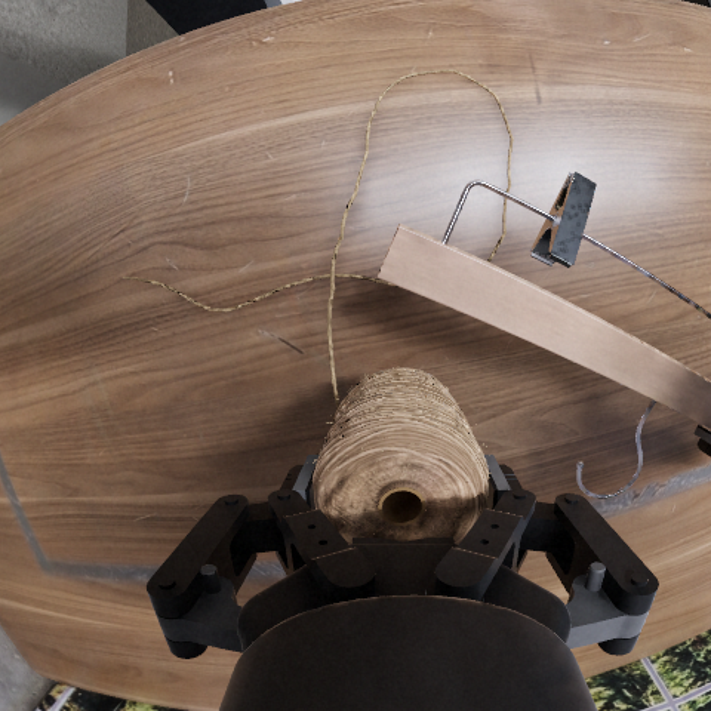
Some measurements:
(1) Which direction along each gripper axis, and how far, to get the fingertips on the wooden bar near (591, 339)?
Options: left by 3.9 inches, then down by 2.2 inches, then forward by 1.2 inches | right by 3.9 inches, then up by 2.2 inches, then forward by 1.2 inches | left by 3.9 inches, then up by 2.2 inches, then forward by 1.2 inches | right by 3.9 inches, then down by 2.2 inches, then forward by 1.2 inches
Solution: right by 3.9 inches, then up by 2.2 inches, then forward by 1.2 inches
